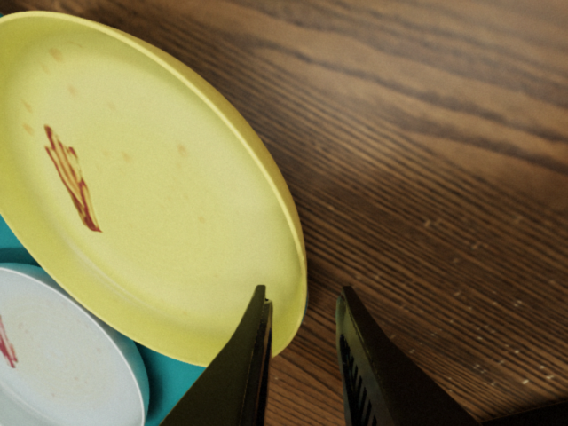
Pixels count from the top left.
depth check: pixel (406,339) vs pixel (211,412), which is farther pixel (406,339)
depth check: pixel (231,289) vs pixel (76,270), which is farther pixel (76,270)
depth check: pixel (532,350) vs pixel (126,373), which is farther pixel (126,373)
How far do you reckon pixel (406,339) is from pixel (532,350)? 5.6 cm
